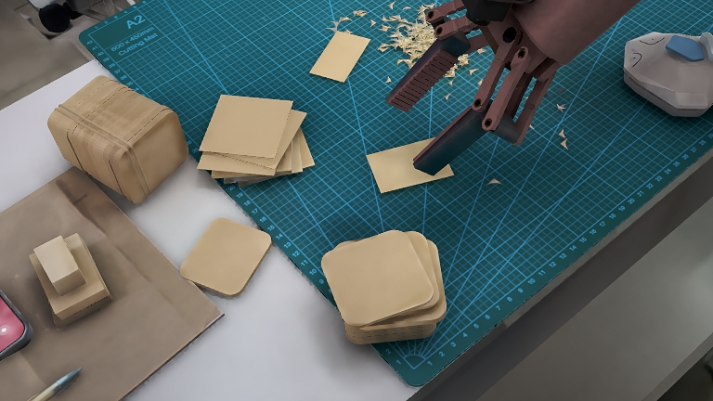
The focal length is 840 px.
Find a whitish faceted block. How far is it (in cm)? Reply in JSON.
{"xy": [666, 61], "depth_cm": 63.3}
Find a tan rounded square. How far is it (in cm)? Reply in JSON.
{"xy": [370, 280], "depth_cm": 52.8}
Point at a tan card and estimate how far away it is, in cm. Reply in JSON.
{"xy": [248, 128], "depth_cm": 64.7}
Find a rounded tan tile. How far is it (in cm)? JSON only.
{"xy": [221, 266], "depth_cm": 58.7}
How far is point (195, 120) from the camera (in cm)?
67.7
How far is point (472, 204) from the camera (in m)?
0.61
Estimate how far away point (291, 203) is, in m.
0.62
